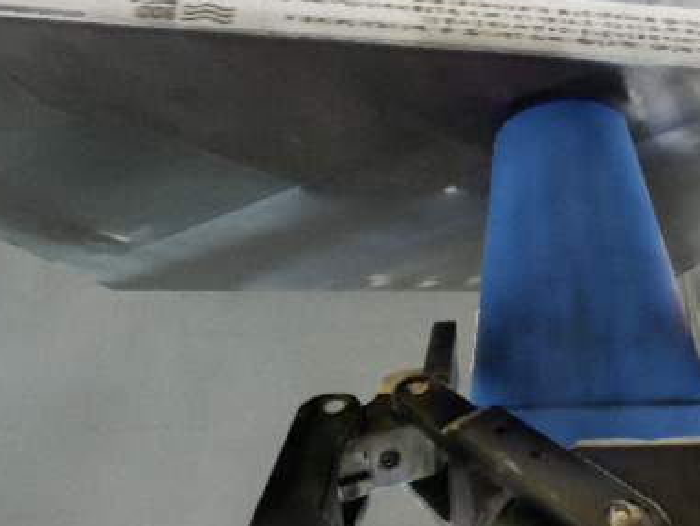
Distance from point 680,61 to point 245,194? Measure in meters. -> 0.208 m
Depth order question: does point 632,103 come after point 686,192 going away from the camera? Reply YES or NO. -> NO
Work out which of point 245,194 and point 157,412 is closer to the camera. -> point 245,194
Estimate the true distance between point 157,412 and point 686,192. Measure in meters. -> 0.551 m
